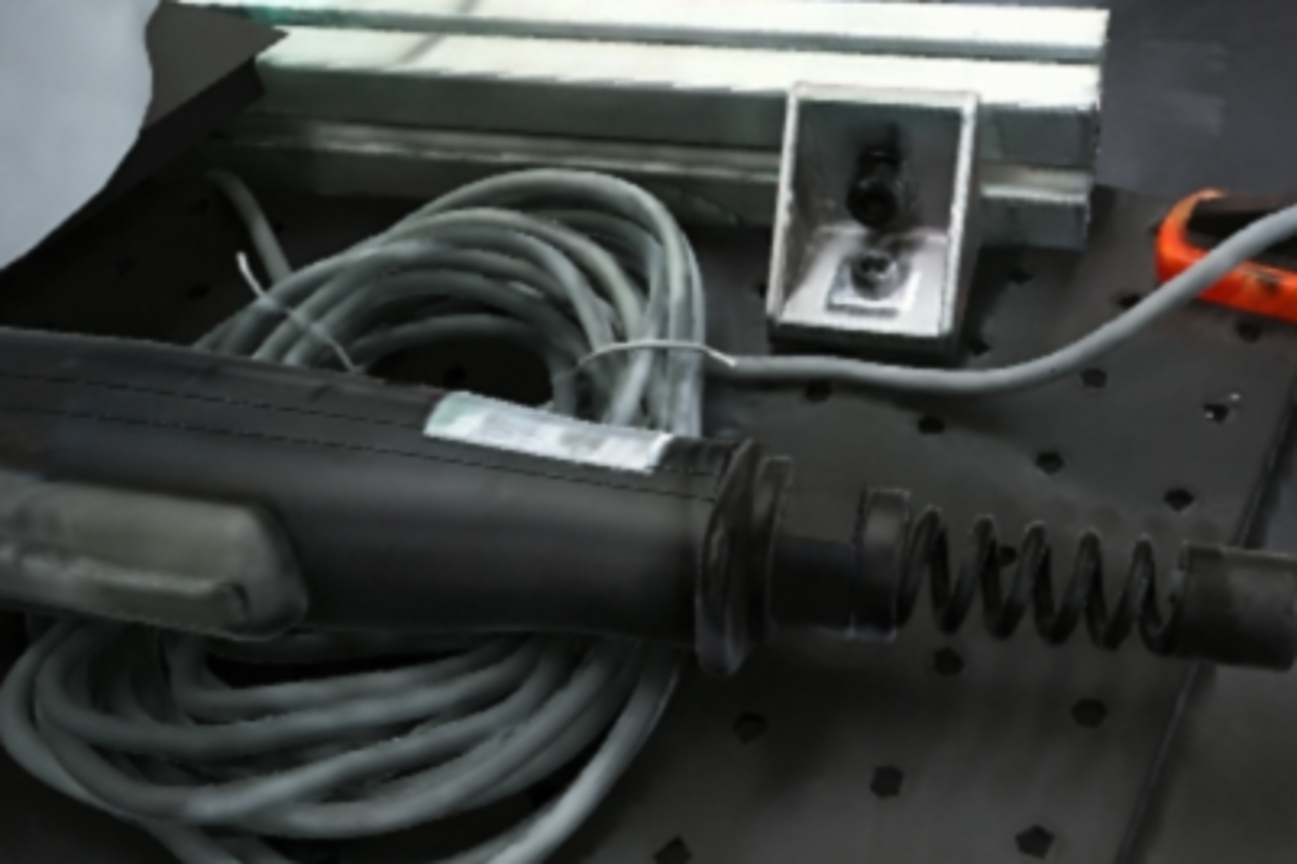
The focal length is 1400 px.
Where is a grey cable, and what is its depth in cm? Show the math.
Position in the image: (525, 710)
Edge pixels: (29, 772), (604, 793)
Size in the image = sqrt((604 - 29)**2 + (793 - 772)**2) = 575 px
Real size ~ 9.0 cm
Distance from the camera = focal length * real size / size in the image = 1400 * 9.0 / 575 = 21.9 cm
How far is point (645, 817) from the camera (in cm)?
22.3
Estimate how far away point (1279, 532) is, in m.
0.27
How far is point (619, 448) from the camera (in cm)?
22.2
